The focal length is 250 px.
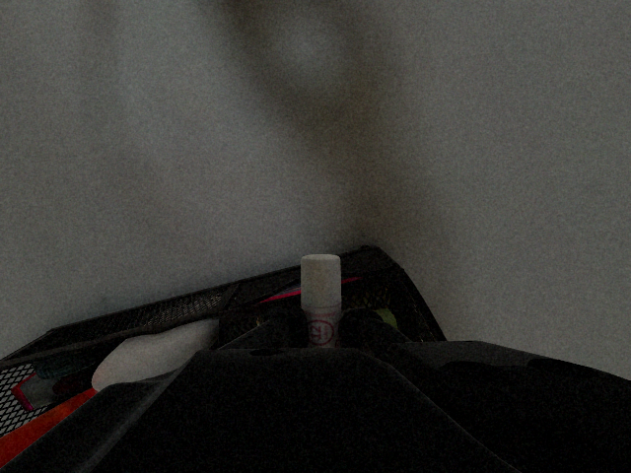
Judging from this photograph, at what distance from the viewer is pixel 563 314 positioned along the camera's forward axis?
0.618ft

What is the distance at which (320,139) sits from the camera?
0.504ft

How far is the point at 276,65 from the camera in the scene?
0.144 metres

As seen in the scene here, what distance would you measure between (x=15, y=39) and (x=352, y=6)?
182 mm

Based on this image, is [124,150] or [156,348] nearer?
[156,348]

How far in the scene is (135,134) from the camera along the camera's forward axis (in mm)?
147

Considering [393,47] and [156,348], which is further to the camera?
[393,47]

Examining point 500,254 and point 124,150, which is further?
point 500,254

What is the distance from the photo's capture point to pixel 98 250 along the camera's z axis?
0.520ft

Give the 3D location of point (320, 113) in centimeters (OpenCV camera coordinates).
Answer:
(0.3, -7.3, 15.1)

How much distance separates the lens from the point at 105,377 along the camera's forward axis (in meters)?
0.101

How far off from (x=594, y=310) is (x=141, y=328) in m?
0.303

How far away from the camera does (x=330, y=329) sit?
9.3 centimetres

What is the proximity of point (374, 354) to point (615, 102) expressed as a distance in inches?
9.10

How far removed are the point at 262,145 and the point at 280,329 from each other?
0.378ft

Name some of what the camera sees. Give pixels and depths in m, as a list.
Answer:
- black mesh organizer (226, 308): 0.127 m

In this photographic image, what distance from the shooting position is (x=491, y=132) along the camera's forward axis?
0.159m

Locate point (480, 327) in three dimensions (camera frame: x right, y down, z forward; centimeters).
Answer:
(12.2, 6.7, 18.6)
